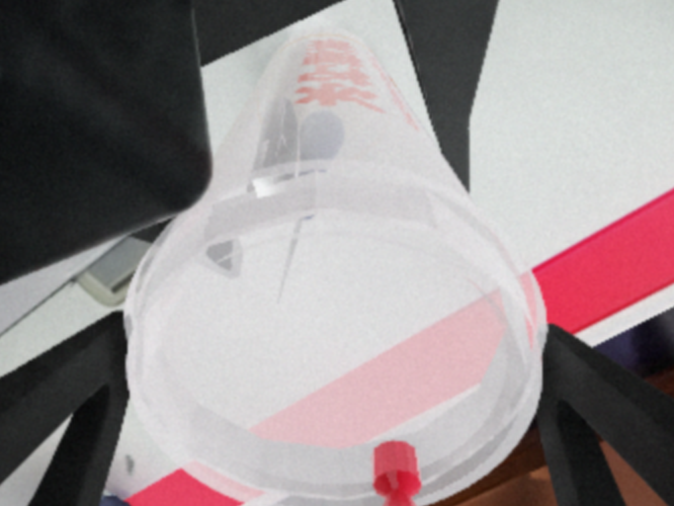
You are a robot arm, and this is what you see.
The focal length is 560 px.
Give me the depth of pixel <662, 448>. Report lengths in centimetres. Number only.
7.7
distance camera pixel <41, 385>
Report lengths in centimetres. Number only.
8.1
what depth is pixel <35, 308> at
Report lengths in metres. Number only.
0.338
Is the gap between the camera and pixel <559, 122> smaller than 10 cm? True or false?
false
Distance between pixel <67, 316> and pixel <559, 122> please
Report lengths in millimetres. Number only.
303
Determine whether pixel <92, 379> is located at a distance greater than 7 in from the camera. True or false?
false
